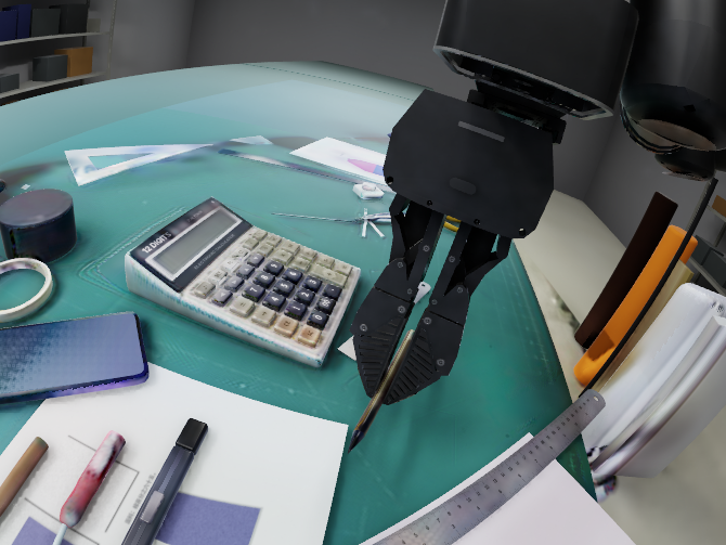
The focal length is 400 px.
What is the distance between the camera and the dark blue smartphone at (55, 351)? Tell me briefly. -> It's about 0.233 m away.
Which object has the greater depth, the metal ruler at (407, 543) or the cream tape roll at (22, 262)? Tell me briefly. -> The cream tape roll lies farther out.
Please tell me the depth of the beige desk calculator at (235, 295) as seen from the camera. Tell me briefly. -> Depth: 0.337 m.
Does the black utility knife at (170, 479) sit beyond the 0.26 m mark from the camera? Answer yes or no. -> No
